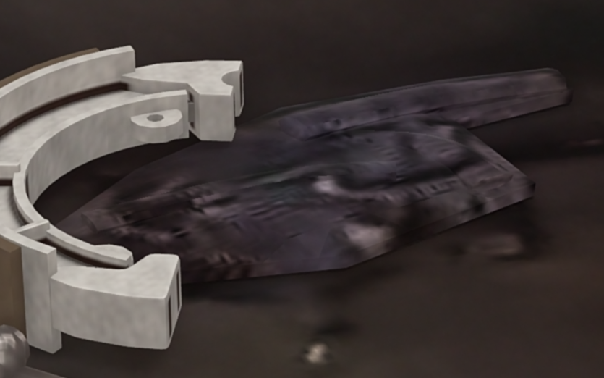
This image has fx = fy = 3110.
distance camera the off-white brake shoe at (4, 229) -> around 68.2 cm
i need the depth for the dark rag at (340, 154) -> around 75.6 cm
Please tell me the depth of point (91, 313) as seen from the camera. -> around 67.3 cm
